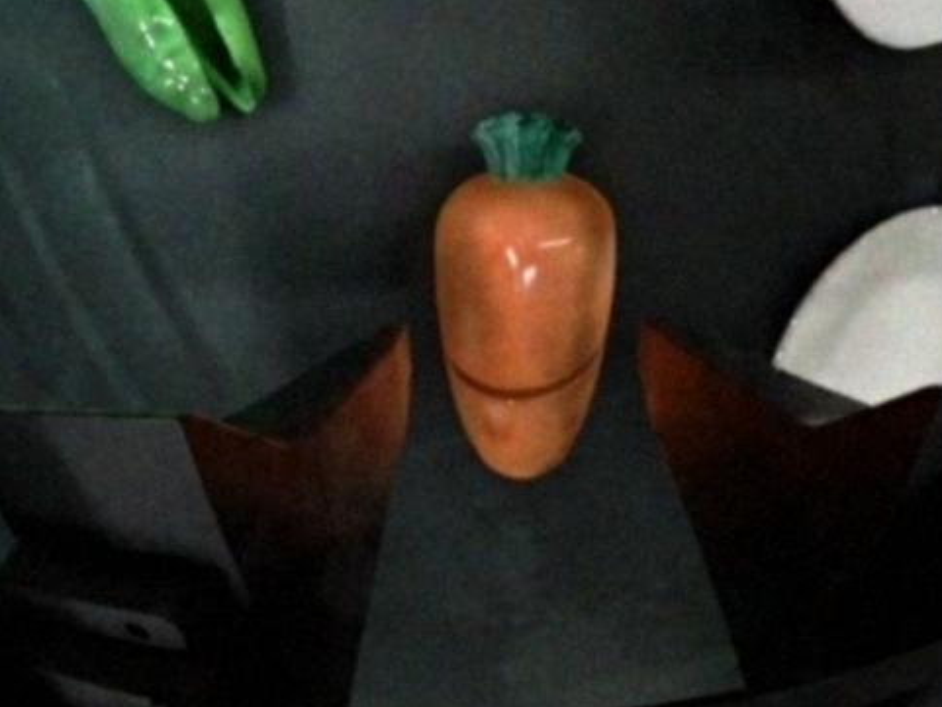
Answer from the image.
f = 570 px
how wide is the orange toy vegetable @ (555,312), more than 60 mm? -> Nope.
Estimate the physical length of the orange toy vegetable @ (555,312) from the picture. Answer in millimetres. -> 50 mm.
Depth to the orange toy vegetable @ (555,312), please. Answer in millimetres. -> 98 mm.
